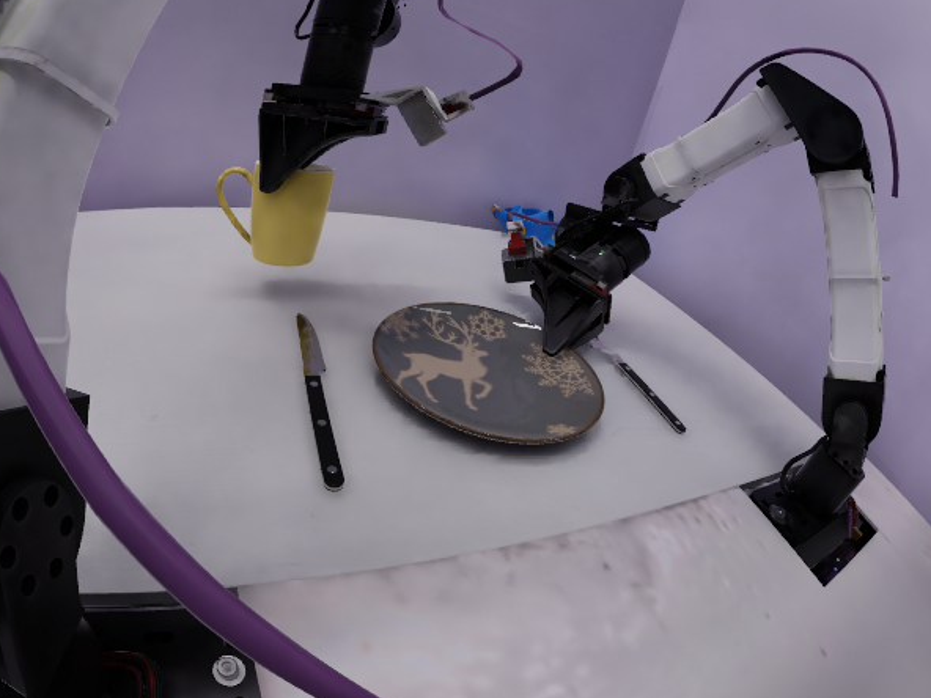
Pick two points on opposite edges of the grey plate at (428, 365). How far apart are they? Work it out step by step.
True span ≈ 21.3 cm
Opposite edges: (373, 334), (603, 411)
Span in the image = √((603 - 373)² + (411 - 334)²) = 243 px
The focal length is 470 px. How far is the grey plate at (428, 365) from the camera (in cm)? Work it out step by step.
Distance from the camera = focal length · true span / span in the image = 470 · 21.3 / 243 = 41.2 cm
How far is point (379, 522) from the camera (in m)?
0.267
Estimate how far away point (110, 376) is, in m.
0.289
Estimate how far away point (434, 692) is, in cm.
18.8
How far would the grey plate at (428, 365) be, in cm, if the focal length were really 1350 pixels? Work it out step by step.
Distance from the camera = focal length · true span / span in the image = 1350 · 21.3 / 243 = 118.3 cm
